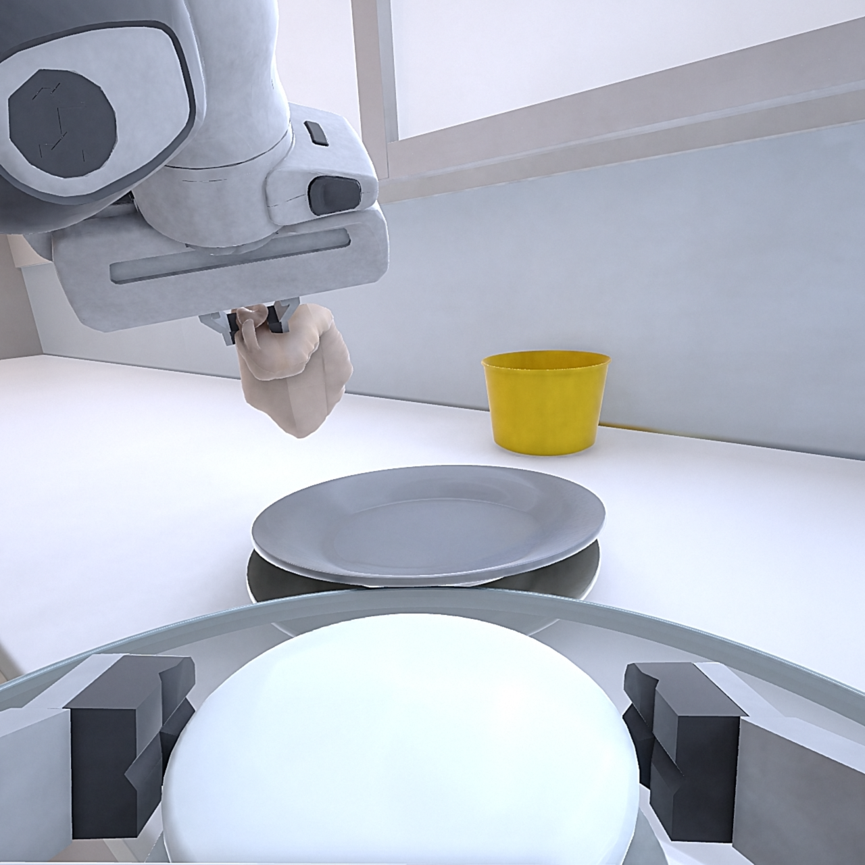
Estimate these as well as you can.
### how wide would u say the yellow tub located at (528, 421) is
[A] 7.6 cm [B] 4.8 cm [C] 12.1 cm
[C] 12.1 cm

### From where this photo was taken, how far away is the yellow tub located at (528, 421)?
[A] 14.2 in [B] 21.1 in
[B] 21.1 in

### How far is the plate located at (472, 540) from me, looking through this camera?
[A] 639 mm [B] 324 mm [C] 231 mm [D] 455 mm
[B] 324 mm

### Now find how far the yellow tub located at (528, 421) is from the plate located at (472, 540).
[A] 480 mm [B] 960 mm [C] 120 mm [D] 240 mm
[D] 240 mm

